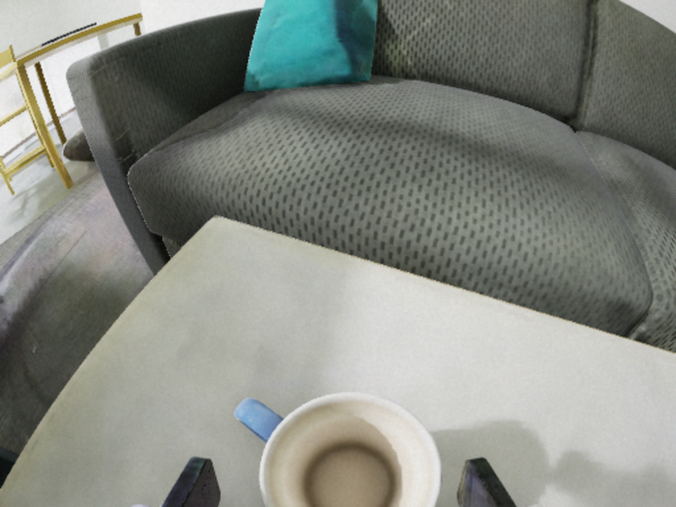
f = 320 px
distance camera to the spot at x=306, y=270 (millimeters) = 245
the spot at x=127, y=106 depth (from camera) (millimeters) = 409
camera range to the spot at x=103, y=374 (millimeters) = 176
